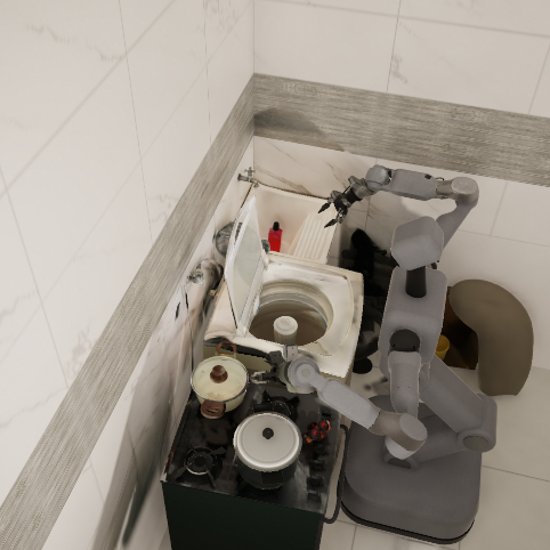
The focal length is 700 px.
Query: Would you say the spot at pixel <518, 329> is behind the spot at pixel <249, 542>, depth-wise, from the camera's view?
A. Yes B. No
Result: A
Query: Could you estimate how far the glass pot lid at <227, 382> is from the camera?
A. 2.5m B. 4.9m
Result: A
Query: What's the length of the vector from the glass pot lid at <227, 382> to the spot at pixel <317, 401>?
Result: 0.4m.
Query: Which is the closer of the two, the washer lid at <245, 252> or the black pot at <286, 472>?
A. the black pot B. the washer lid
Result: A
